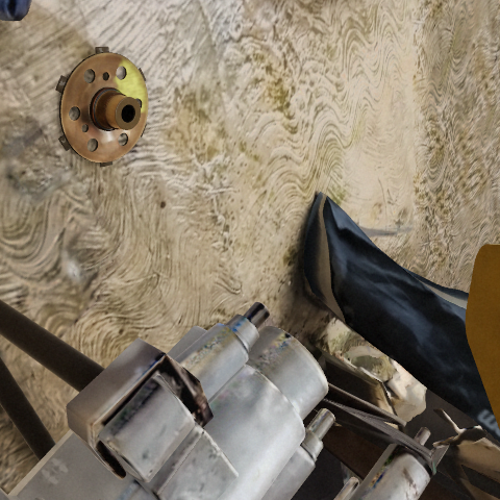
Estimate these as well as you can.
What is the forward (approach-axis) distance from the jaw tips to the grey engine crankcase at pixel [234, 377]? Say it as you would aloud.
two hundred forty millimetres
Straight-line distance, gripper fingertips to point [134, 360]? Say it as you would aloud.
two hundred thirty-two millimetres
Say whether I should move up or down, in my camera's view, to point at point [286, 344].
down
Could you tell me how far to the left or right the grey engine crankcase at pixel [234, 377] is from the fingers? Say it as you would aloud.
thirty-six millimetres right
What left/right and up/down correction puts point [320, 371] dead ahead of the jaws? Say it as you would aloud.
eighty-nine millimetres right / one hundred ninety-two millimetres down
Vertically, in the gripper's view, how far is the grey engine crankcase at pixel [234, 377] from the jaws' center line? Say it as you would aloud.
one hundred eighty-eight millimetres down
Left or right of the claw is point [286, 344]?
right
